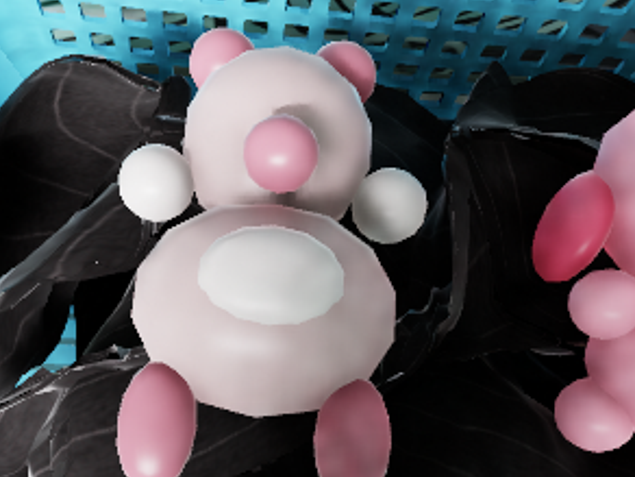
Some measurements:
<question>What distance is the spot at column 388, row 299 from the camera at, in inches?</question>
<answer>3.9 in</answer>
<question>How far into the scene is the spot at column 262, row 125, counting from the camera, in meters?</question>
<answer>0.094 m</answer>
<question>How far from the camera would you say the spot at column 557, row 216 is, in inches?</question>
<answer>4.5 in</answer>
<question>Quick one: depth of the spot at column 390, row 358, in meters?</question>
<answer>0.118 m</answer>
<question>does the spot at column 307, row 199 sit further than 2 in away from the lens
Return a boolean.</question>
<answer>true</answer>
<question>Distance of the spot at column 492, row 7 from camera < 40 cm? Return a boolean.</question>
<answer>true</answer>
